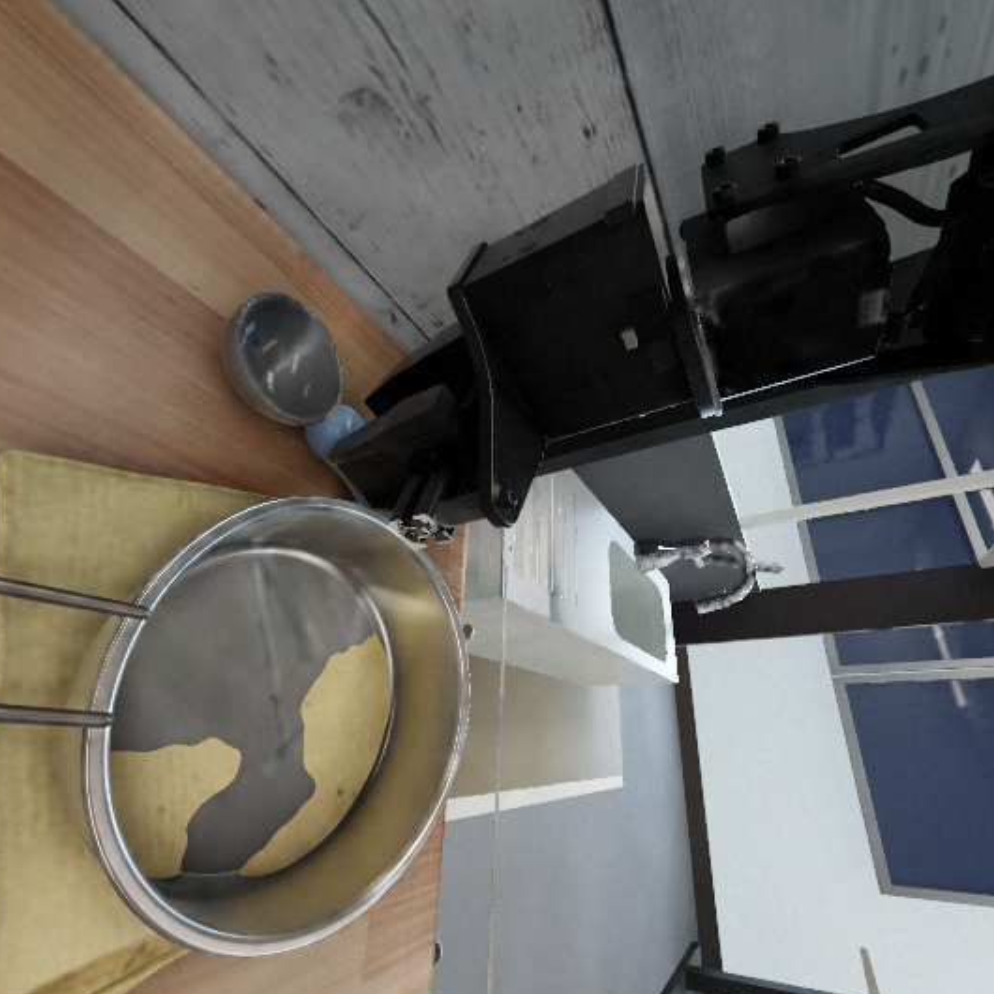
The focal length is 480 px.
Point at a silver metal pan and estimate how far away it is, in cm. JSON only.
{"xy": [308, 601], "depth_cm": 14.1}
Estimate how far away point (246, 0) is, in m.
0.113
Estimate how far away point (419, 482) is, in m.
0.119
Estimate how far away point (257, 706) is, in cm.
12.2
